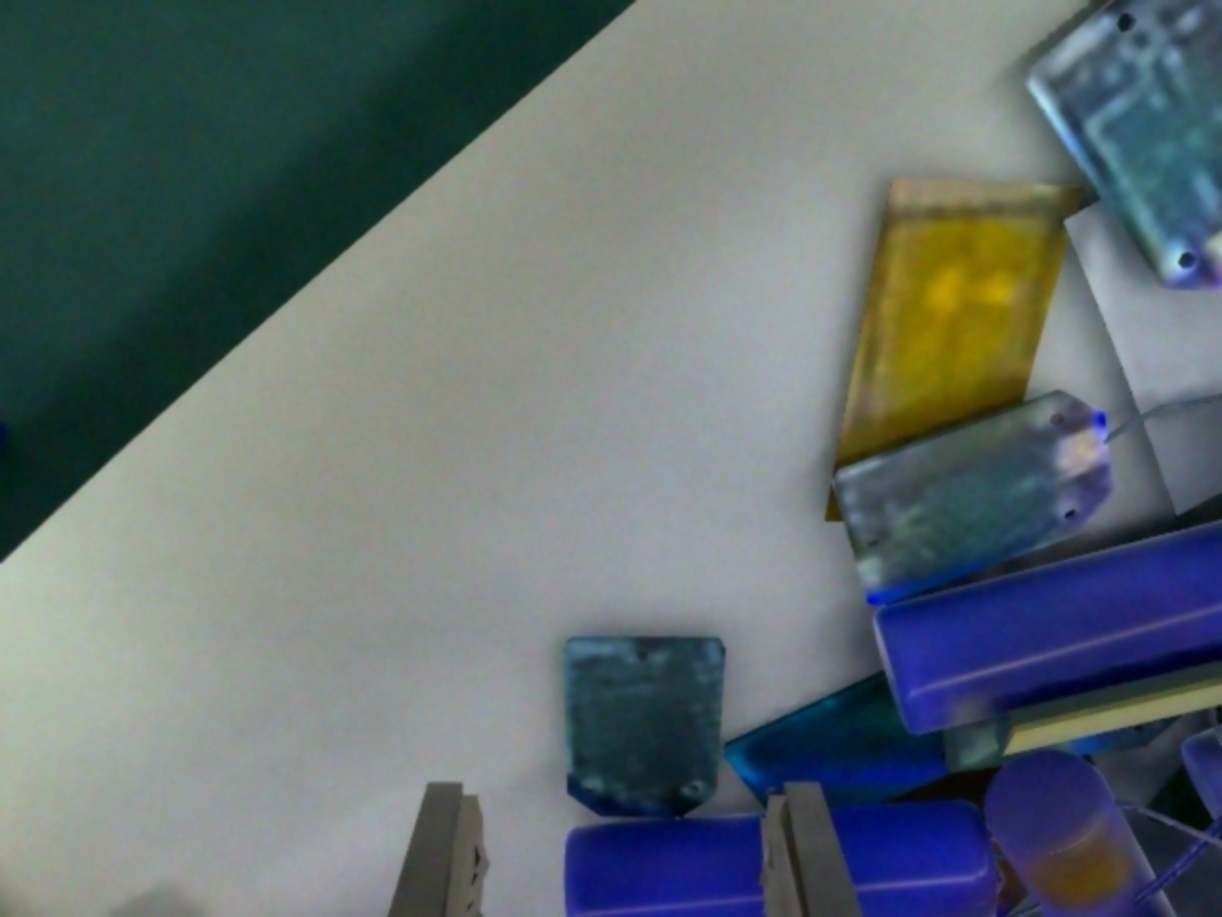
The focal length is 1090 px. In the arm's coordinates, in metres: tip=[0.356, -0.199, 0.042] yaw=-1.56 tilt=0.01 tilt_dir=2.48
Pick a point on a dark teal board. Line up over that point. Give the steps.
Dark teal board: at (621, 728)
Spot straight below the gripper: (621, 674)
Offset right in the image ≈ 0.000 m
Offset up in the image ≈ -0.011 m
Image right, in the arm's axes = (cos(yaw), sin(yaw)) = (cos(-1.56), sin(-1.56)) = (0.011, -1.000)
Image up, in the arm's axes = (-sin(yaw), cos(yaw)) = (1.000, 0.011)
Move = offset right × image right + offset up × image up = 0.000 × (0.011, -1.000) + (-0.011) × (1.000, 0.011) = (-0.011, 0.000) m
Target = tip + move = (0.356, -0.199) + (-0.011, 0.000) = (0.345, -0.199) m
Length of the move = √((-0.011)² + 0.000²) = 0.011 m
Lined up before the move (within 0.02 m)? 0.011 < 0.02, so yes
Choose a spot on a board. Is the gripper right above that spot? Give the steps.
Board: at (930, 505)
Spot straight below the gripper: (621, 674)
Offset right in the image ≈ 0.041 m
Offset up in the image ≈ 0.033 m
Image right, in the arm's axes = (cos(yaw), sin(yaw)) = (cos(-1.56), sin(-1.56)) = (0.011, -1.000)
Image up, in the arm's axes = (-sin(yaw), cos(yaw)) = (1.000, 0.011)
Move = offset right × image right + offset up × image up = 0.041 × (0.011, -1.000) + 0.033 × (1.000, 0.011) = (0.033, -0.041) m
Target = tip + move = (0.356, -0.199) + (0.033, -0.041) = (0.389, -0.240) m
Length of the move = √(0.033² + (-0.041)²) = 0.053 m
Lined up (within 0.02 m)? 0.053 ≥ 0.02, so no
